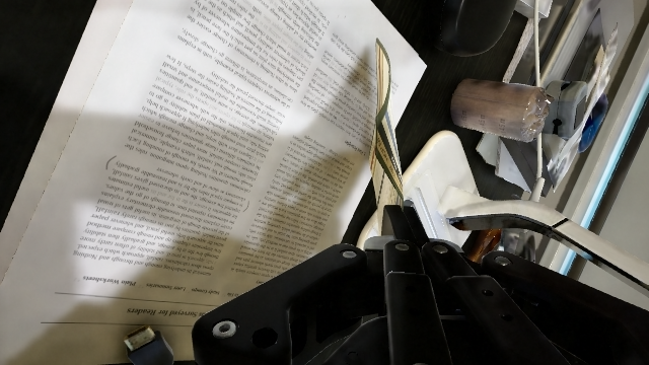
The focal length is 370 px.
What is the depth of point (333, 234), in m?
0.317
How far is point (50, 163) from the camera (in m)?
0.175
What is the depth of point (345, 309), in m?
0.121
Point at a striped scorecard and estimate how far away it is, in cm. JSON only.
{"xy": [388, 173], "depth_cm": 15.1}
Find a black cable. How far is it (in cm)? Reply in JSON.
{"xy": [140, 339], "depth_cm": 22.1}
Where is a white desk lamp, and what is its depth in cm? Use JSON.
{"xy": [532, 214], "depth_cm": 33.8}
